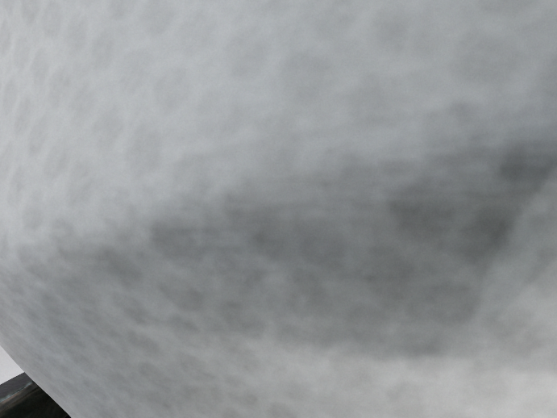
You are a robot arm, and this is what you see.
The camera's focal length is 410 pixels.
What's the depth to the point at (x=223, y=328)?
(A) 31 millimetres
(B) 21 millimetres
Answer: A
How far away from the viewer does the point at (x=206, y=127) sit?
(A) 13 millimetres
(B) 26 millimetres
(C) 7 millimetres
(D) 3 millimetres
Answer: B
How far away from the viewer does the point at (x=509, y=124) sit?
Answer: 21 millimetres
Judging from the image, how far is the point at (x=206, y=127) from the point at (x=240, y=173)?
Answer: 4 millimetres
